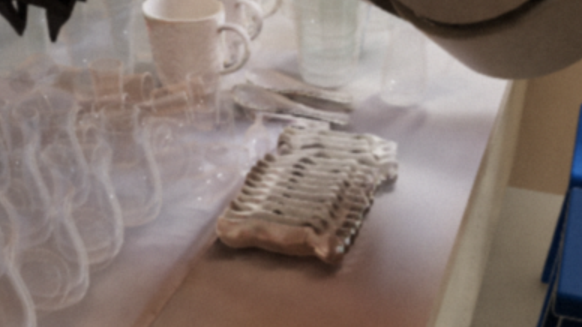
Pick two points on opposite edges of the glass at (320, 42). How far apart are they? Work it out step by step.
Real span ≈ 7.0 cm
Edge pixels: (295, 40), (359, 46)
Span in the image = √((359 − 295)² + (46 − 40)²) = 64 px
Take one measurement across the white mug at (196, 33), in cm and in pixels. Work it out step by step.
Real span ≈ 9.2 cm
Edge pixels: (150, 43), (238, 25)
Span in the image = √((238 − 150)² + (43 − 25)²) = 90 px
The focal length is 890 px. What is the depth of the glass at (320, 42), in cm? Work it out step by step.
Distance = focal length × real span / span in the image = 890 × 7.0 / 64 = 97.3 cm
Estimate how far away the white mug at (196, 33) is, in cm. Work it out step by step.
Distance = focal length × real span / span in the image = 890 × 9.2 / 90 = 91.0 cm
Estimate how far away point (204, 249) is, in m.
0.709
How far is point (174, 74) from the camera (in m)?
0.917
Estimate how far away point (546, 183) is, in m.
2.415
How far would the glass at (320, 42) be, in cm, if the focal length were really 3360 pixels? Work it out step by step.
Distance = focal length × real span / span in the image = 3360 × 7.0 / 64 = 367.5 cm
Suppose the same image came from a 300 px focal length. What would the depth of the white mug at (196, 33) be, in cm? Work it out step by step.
Distance = focal length × real span / span in the image = 300 × 9.2 / 90 = 30.7 cm
